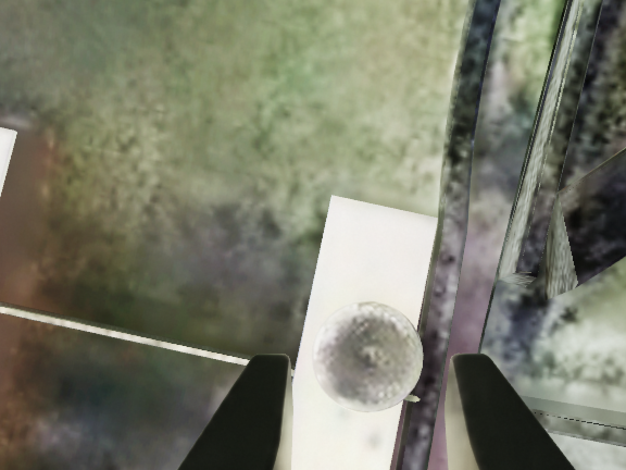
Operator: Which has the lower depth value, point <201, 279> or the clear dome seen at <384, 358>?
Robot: The clear dome seen at <384, 358>.
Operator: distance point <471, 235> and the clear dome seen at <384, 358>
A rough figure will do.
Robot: Approx. 1 in.
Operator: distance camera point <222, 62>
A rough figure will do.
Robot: Approx. 5 in.
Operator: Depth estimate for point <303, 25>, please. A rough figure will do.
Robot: Approx. 5 in.
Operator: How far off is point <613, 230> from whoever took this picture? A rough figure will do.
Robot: Approx. 4 in.
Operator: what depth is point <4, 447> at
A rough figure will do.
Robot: Approx. 5 in.
